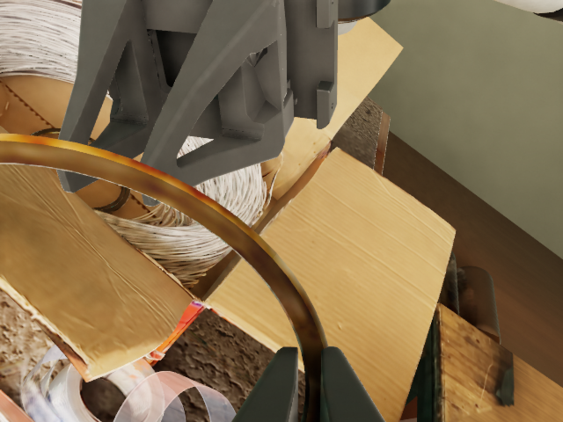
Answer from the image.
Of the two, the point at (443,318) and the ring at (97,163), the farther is the point at (443,318).
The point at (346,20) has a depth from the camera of 33.5 cm.
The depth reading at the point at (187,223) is 53.2 cm.
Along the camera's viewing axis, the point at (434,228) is 61.9 cm out.
